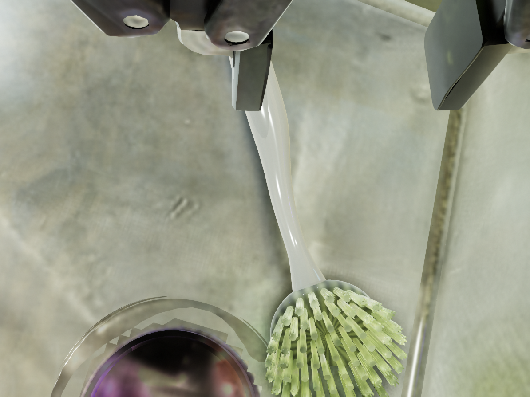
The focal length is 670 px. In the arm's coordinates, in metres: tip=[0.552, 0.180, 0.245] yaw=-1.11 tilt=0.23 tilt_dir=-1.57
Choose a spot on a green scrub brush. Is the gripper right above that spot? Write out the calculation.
Green scrub brush: at (312, 321)
Where the gripper would land: (207, 198)
Offset right in the picture ≈ 0.048 m
Offset up in the picture ≈ -0.063 m
Picture right, in the arm's axes = (cos(yaw), sin(yaw)) = (cos(-1.11), sin(-1.11)) = (0.445, -0.896)
Picture up, in the arm's axes = (-sin(yaw), cos(yaw)) = (0.896, 0.445)
Move = offset right * picture right + offset up * picture up = 0.048 * (0.445, -0.896) + (-0.063) * (0.896, 0.445) = (-0.035, -0.071) m
Target = tip + move = (0.552, 0.180) + (-0.035, -0.071) = (0.517, 0.109) m
Length of the move = sqrt((-0.035)^2 + (-0.071)^2) = 0.079 m
Lined up (within 0.02 m)? 0.079 >= 0.02, so no
